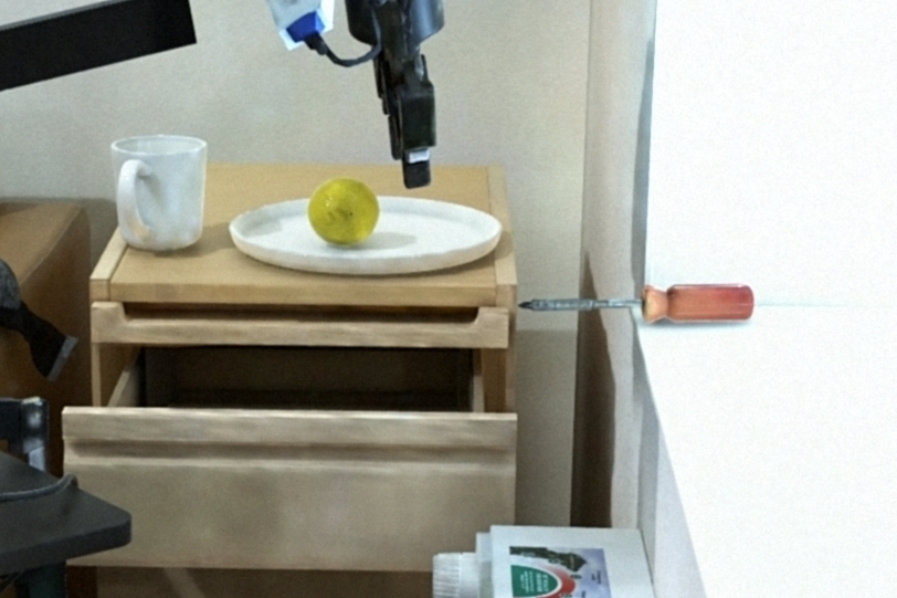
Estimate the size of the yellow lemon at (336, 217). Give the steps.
Actual size: about 6.7 cm
Edge pixels: (318, 236), (368, 186)
Size in pixels = sqrt((368 - 318)^2 + (236 - 186)^2) = 71 px
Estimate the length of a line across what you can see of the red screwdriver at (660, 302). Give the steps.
Actual size: about 18.8 cm
Edge pixels: (519, 304), (754, 302)
Size in pixels = sqrt((754 - 519)^2 + (304 - 302)^2) = 235 px
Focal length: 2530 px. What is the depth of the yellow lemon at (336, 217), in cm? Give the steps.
Distance from the camera = focal length * actual size / size in pixels = 2530 * 6.7 / 71 = 238.7 cm
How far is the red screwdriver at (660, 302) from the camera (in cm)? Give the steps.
Distance from the camera = focal length * actual size / size in pixels = 2530 * 18.8 / 235 = 202.4 cm
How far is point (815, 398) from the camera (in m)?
1.83
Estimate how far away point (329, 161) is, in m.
3.03
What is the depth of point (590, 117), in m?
2.90
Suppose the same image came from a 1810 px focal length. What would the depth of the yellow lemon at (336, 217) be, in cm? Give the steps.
Distance from the camera = focal length * actual size / size in pixels = 1810 * 6.7 / 71 = 170.8 cm
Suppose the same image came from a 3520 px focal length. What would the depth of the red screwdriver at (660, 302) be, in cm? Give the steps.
Distance from the camera = focal length * actual size / size in pixels = 3520 * 18.8 / 235 = 281.6 cm
